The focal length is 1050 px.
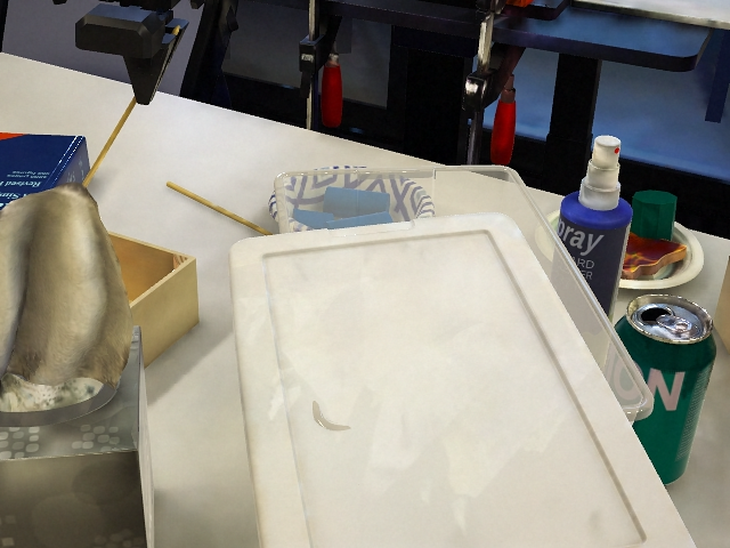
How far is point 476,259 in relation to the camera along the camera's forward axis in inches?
27.59

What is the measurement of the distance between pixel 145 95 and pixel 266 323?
0.370m

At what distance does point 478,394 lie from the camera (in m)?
0.590

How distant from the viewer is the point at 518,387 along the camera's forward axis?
594 millimetres

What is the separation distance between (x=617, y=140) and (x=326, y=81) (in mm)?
569

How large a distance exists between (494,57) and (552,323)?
0.523 meters

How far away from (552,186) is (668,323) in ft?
4.796

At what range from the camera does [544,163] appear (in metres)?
2.079

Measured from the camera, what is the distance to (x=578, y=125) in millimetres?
2014

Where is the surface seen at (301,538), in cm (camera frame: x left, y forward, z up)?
(3.0, 50.2, -12.6)

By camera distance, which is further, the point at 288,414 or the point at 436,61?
the point at 436,61

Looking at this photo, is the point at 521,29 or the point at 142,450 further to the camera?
the point at 521,29

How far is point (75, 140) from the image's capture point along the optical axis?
103.9 centimetres

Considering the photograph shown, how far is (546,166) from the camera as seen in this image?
81.86 inches

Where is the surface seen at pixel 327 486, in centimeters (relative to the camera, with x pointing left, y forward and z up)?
(1.9, 53.3, -10.8)

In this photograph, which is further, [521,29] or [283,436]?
[521,29]

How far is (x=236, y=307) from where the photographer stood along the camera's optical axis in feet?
2.155
